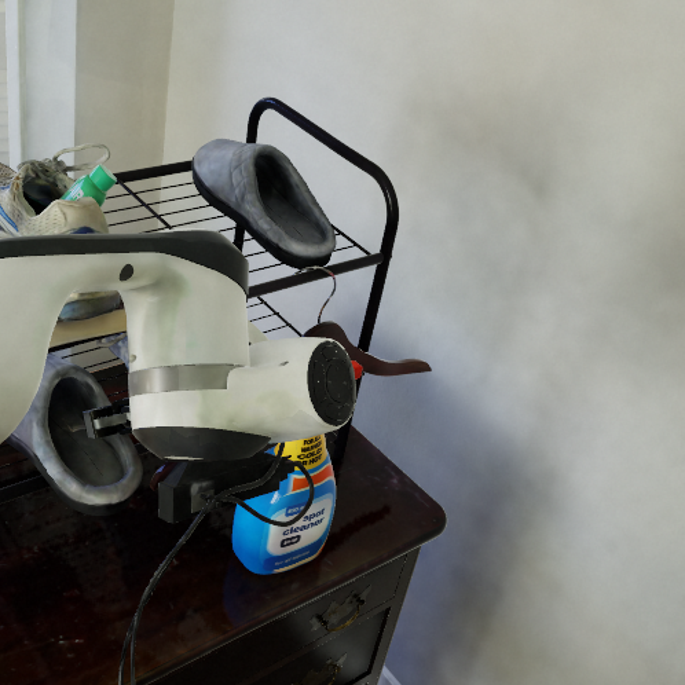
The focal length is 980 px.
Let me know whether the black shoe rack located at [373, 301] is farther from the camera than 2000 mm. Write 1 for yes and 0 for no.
0

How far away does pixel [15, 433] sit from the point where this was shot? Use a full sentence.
The camera sees pixel [15, 433] at a depth of 1018 mm.

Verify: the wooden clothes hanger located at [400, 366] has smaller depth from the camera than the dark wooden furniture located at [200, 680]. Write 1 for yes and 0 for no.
0

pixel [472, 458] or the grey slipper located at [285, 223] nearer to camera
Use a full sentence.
Of pixel [472, 458] and the grey slipper located at [285, 223], the shallower in depth is the grey slipper located at [285, 223].

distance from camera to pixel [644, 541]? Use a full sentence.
The estimated depth of pixel [644, 541] from the camera is 1343 mm.

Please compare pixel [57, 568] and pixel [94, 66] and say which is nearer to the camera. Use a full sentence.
From the camera's viewpoint, the closer of pixel [57, 568] and pixel [94, 66] is pixel [57, 568].

